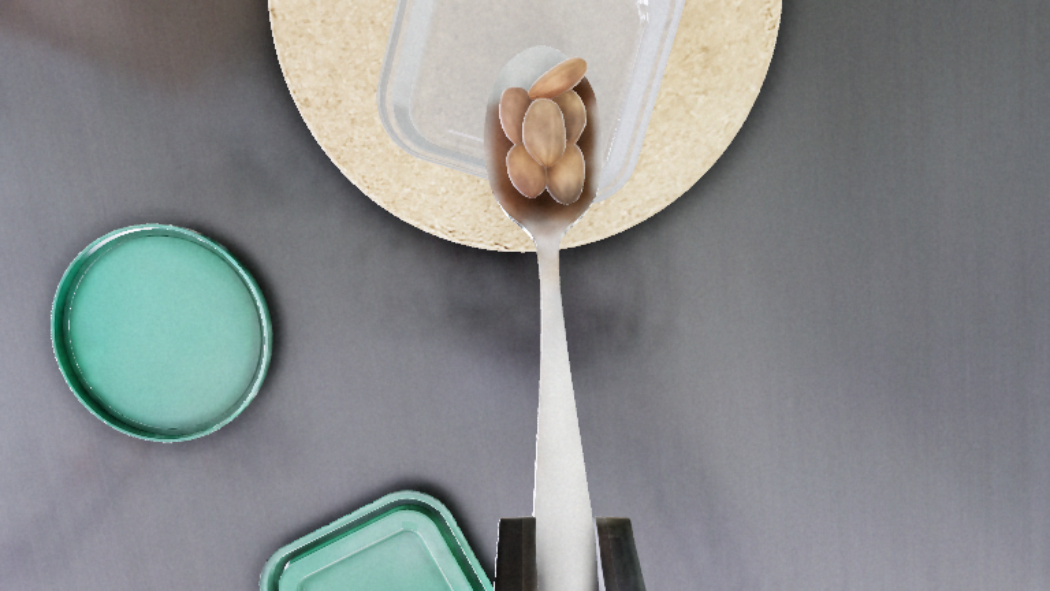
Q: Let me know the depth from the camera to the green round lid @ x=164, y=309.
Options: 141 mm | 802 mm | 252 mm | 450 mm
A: 252 mm
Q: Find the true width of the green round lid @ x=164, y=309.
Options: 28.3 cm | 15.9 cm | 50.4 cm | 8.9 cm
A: 8.9 cm
